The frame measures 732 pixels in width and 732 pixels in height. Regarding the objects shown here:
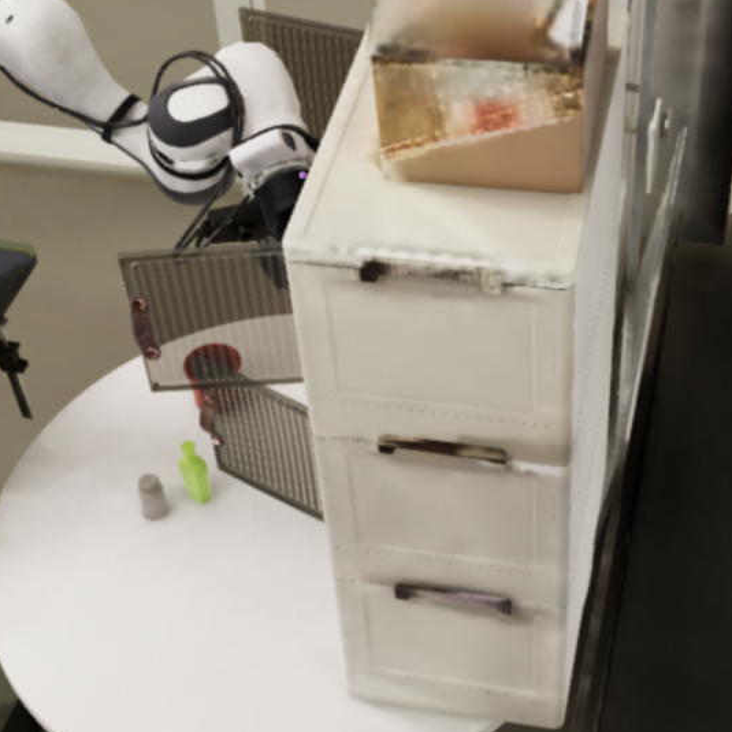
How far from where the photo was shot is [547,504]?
1840 mm

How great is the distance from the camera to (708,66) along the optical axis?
3548mm

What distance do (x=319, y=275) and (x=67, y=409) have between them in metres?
1.092

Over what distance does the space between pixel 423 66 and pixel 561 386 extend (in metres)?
0.363

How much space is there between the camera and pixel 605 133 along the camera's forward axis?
1.750 m

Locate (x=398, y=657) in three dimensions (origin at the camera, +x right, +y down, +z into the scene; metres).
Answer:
(0.043, 0.382, 2.136)

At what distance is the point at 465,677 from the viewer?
7.003ft

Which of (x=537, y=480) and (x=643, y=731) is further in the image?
(x=643, y=731)

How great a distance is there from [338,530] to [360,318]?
0.365 meters

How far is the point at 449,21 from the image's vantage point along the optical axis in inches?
62.91

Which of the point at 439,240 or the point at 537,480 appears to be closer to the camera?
the point at 439,240

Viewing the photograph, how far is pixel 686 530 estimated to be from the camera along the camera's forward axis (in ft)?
10.875

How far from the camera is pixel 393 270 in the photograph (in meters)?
1.622

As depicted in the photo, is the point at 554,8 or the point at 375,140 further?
the point at 375,140

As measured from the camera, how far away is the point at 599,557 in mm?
3281

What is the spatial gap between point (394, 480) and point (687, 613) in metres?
1.469

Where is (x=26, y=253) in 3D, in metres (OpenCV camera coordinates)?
(-0.536, -0.177, 2.579)
